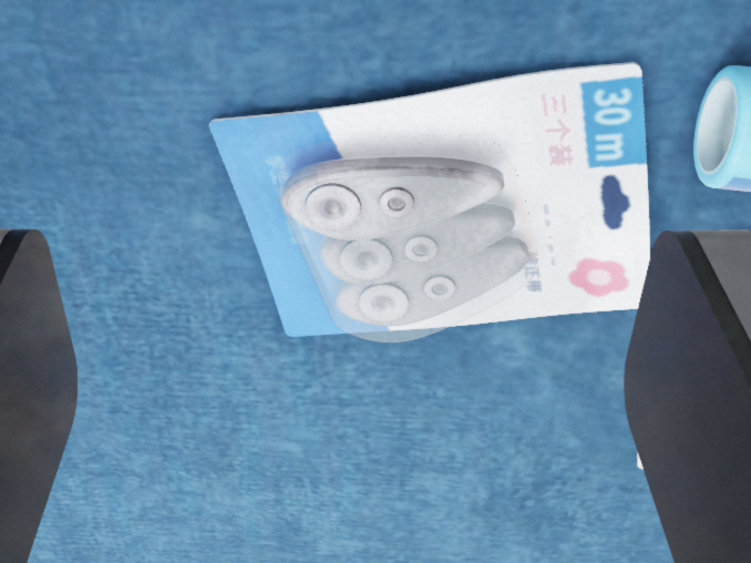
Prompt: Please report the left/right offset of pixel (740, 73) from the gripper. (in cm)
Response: right by 14.1 centimetres

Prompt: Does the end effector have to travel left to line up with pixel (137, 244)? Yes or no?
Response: yes

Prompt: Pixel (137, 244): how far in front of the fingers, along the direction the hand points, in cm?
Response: 28.9 centimetres

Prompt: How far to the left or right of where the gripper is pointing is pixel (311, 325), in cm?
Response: left by 1.9 centimetres

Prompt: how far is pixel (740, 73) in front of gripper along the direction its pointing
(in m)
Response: 0.249 metres

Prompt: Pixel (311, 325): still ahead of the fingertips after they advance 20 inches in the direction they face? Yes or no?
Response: no

